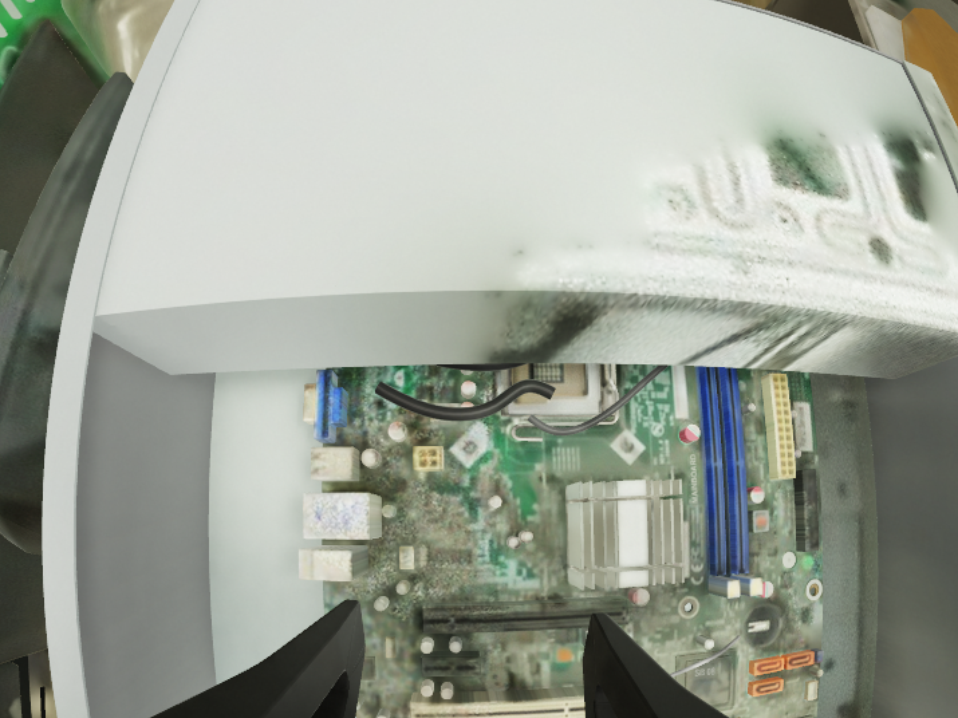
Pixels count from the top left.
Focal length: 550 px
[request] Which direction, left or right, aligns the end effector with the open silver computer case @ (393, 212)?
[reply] Hmm, left.
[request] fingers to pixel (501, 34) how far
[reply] It's 18 centimetres.
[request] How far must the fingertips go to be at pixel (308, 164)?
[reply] Estimated at 13 centimetres.
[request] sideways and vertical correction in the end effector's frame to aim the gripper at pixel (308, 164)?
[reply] It's 5 centimetres left and 10 centimetres up in the gripper's frame.
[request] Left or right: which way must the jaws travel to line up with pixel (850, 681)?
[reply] Easy: right.
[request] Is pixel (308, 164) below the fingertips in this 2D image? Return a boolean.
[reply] False.
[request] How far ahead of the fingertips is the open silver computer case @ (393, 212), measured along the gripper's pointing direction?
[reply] Estimated 7 centimetres.
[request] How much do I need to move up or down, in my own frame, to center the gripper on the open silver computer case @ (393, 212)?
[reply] About 8 centimetres up.
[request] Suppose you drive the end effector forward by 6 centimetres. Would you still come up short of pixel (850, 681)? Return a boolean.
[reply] True
